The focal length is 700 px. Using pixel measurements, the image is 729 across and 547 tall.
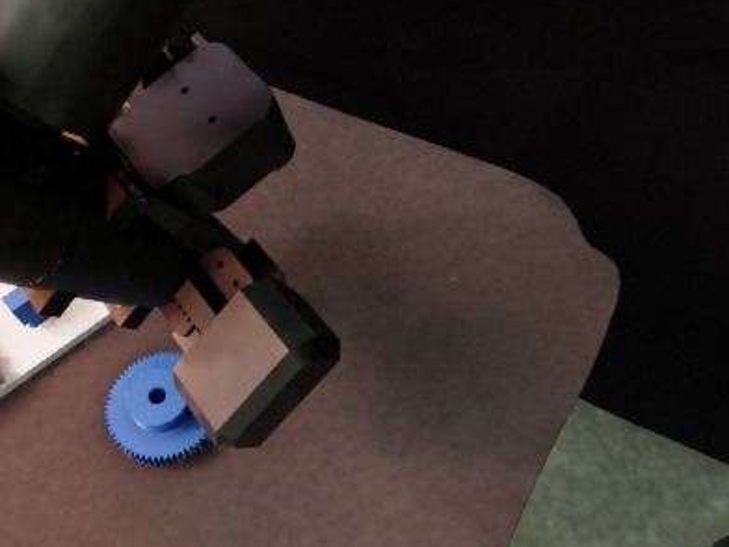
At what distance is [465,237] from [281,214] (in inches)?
4.49

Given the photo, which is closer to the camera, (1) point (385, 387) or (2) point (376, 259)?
(1) point (385, 387)

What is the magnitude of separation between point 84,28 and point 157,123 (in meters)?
0.08

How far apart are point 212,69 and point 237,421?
13.4 cm

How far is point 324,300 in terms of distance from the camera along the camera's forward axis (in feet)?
1.32

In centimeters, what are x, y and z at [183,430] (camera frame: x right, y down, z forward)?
(-9.4, 8.1, 34.8)

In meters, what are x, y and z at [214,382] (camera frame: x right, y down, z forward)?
(-0.057, 0.042, 0.259)

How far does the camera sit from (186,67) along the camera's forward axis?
0.27 metres

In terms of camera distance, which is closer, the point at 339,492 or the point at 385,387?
the point at 339,492

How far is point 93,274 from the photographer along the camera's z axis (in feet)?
0.80

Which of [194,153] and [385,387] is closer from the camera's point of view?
[194,153]

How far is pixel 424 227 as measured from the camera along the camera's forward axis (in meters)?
0.43

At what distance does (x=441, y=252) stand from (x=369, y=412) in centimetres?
11.1

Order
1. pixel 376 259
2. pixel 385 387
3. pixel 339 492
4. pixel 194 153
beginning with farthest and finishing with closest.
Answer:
pixel 376 259 > pixel 385 387 > pixel 339 492 > pixel 194 153

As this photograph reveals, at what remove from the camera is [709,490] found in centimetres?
120.0

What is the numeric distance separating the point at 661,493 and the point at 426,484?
1005 mm

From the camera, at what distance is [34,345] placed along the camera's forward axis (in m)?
0.38

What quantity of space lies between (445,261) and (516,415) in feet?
0.33

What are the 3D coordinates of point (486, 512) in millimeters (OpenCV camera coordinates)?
(58, 116, 337)

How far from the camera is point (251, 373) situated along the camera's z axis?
25.3 cm

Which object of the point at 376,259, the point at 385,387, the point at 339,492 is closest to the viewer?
the point at 339,492

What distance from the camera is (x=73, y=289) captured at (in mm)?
246

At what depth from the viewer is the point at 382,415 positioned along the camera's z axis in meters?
0.36
